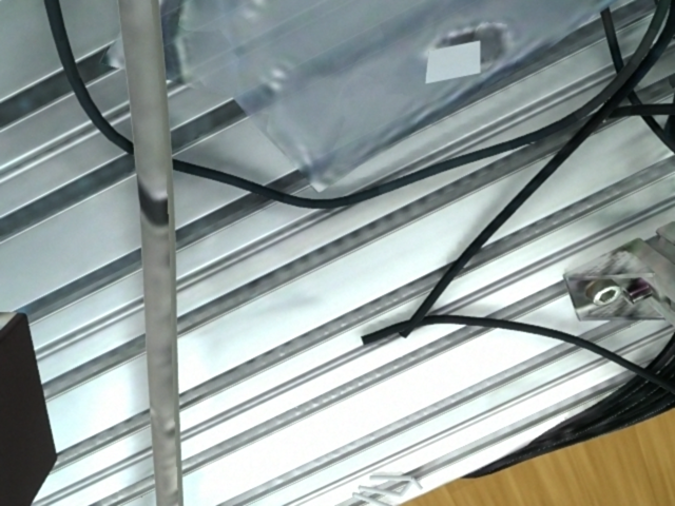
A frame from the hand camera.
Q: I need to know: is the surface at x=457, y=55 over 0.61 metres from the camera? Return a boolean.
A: false
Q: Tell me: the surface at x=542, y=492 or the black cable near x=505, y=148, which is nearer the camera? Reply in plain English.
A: Closer: the black cable near x=505, y=148
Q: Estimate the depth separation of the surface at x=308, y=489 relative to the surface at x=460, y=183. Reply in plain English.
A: Looks like 0.060 metres.
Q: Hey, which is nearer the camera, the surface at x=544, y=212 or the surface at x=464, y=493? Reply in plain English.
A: Pretty sure it's the surface at x=544, y=212.
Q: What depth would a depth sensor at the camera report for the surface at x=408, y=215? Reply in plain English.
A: Estimated at 0.317 metres.
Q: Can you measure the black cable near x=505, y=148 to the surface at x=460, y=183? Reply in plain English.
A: About 0.040 metres.
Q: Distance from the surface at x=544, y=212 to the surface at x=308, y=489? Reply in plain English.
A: Estimated: 0.207 metres.
